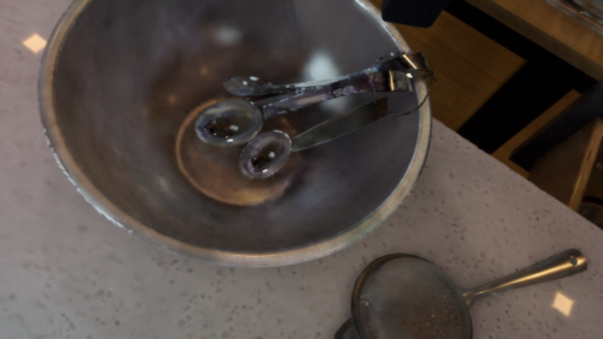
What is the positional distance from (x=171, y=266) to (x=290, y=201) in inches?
3.19

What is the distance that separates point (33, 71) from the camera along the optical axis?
0.292 metres

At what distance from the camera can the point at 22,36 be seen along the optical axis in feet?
0.991

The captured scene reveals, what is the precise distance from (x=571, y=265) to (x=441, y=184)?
0.336ft

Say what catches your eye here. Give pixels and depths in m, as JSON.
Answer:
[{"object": "small metal strainer", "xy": [415, 307], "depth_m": 0.249}, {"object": "measuring spoons", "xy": [240, 124], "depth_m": 0.294}]

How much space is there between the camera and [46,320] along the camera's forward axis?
0.229m

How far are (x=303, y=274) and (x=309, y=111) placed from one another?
0.374 feet

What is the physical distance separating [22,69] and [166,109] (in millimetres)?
98

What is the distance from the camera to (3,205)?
0.820 ft

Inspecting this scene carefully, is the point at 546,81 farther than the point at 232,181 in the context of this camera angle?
Yes

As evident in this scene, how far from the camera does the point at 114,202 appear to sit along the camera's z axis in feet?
0.608

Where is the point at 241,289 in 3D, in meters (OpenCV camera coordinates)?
(-0.034, 0.069, 0.256)

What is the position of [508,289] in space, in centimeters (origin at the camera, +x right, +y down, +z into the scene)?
(13.4, 7.8, 28.8)

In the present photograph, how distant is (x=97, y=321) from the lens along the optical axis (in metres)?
0.233

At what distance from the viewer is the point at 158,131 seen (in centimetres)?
28.2

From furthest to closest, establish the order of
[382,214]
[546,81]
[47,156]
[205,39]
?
[546,81]
[205,39]
[47,156]
[382,214]

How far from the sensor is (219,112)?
0.292 m

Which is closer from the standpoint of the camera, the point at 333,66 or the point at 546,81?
the point at 333,66
